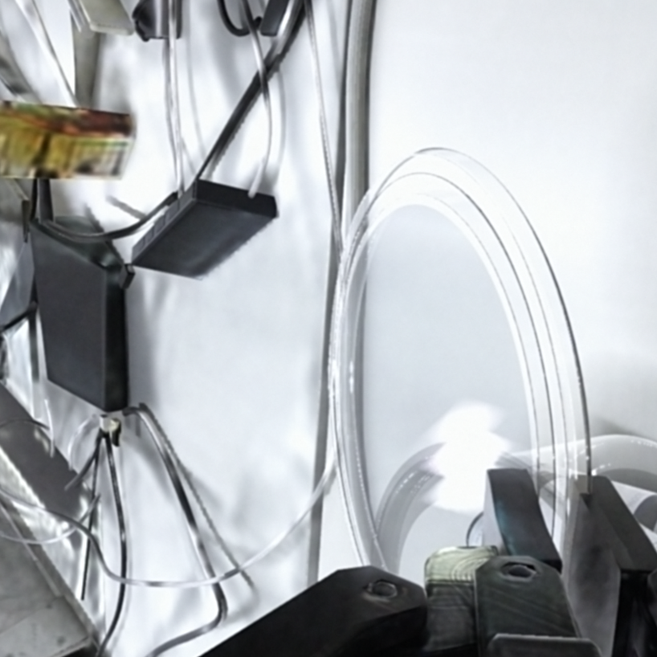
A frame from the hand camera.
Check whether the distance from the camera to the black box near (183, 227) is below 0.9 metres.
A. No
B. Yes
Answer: B.
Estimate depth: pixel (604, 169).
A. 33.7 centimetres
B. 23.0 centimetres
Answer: A.
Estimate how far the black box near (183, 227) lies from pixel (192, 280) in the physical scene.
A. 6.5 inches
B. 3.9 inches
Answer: B.
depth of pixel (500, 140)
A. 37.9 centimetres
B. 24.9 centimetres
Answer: A.
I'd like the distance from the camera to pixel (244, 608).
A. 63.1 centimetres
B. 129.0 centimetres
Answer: A.
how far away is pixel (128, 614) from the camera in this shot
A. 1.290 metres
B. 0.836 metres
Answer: B.
